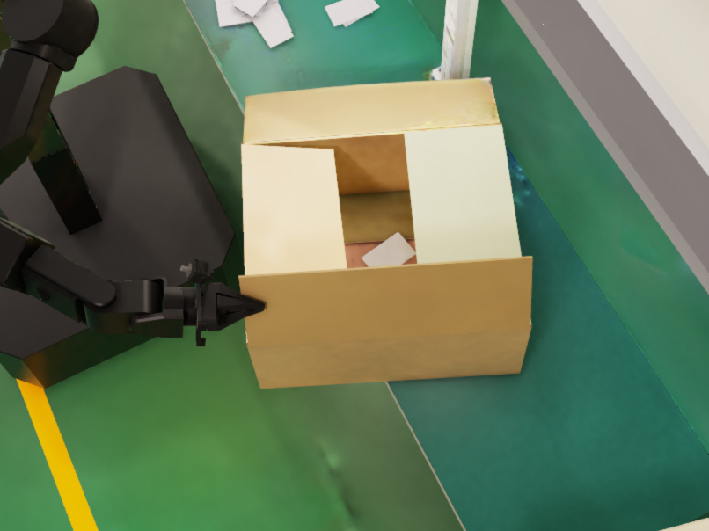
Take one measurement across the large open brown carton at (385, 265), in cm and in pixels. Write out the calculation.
Actual span ~ 52.1 cm
Edge pixels: (374, 83), (392, 380)
Span in the image = sqrt((392 - 374)**2 + (380 - 83)**2) = 298 px
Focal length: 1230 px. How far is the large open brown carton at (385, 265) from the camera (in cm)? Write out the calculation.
Distance from the camera = focal length * actual span / span in the image = 1230 * 52.1 / 298 = 215.0 cm
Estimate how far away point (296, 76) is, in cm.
242.4
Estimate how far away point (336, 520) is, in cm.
269.8
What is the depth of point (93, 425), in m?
2.858
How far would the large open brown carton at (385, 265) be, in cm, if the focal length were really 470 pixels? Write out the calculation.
Distance from the camera = focal length * actual span / span in the image = 470 * 52.1 / 298 = 82.2 cm
